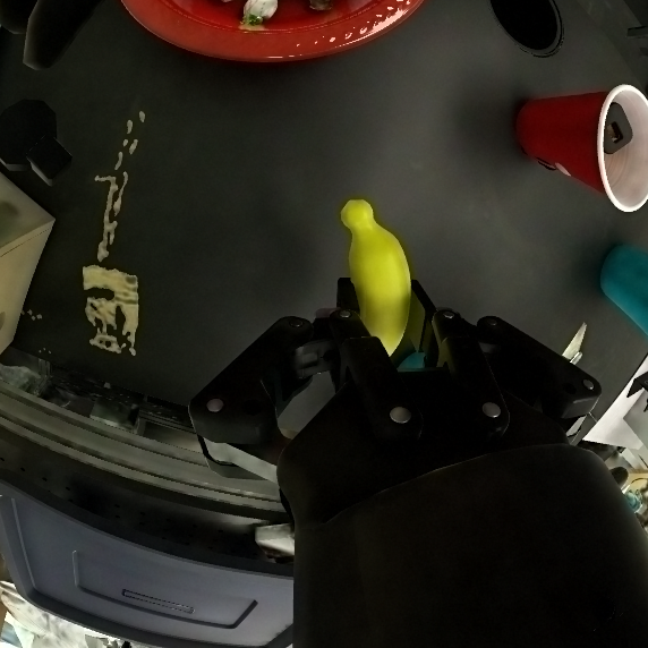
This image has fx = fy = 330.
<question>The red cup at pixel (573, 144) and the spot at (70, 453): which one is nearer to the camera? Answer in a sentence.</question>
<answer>Of the red cup at pixel (573, 144) and the spot at (70, 453), the one in front from the camera's view is the red cup at pixel (573, 144).</answer>
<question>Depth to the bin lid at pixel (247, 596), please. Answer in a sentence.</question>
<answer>The estimated depth of the bin lid at pixel (247, 596) from the camera is 24.7 centimeters.</answer>
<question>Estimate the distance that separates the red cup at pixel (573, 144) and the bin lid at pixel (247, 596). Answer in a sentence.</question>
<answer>From the red cup at pixel (573, 144) to the bin lid at pixel (247, 596) it is 44.8 centimeters.</answer>
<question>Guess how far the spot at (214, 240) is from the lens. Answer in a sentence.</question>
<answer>The camera is separated from the spot at (214, 240) by 21.2 centimeters.</answer>
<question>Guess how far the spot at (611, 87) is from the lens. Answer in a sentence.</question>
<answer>The spot at (611, 87) has a depth from the camera of 17.5 centimeters.</answer>
